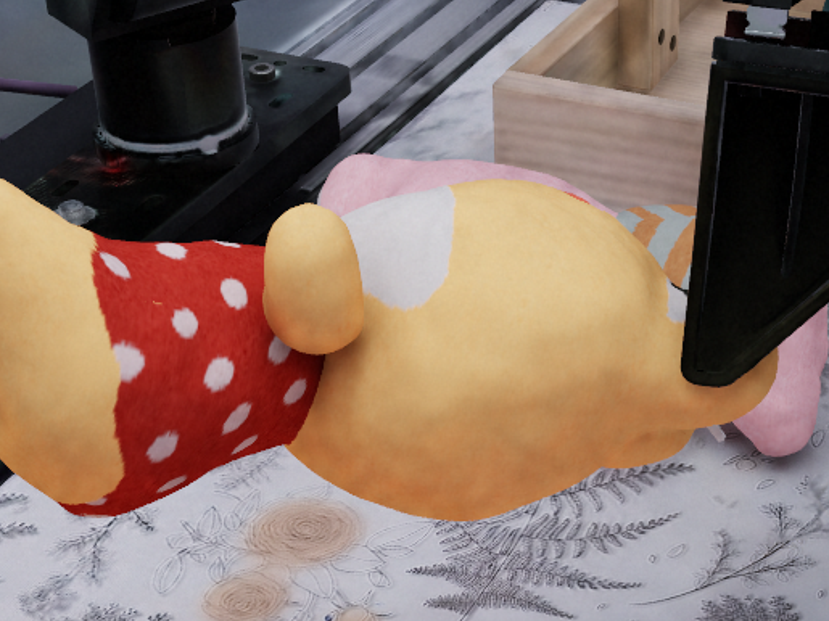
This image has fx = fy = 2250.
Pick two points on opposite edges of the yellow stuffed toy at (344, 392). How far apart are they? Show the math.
Real span ≈ 6.9 cm
Edges: (344, 490), (346, 214)
Apparent span = sqrt((346 - 344)^2 + (490 - 214)^2) = 276 px
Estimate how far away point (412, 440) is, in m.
0.54
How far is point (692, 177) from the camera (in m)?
0.95
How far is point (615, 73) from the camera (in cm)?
105.5
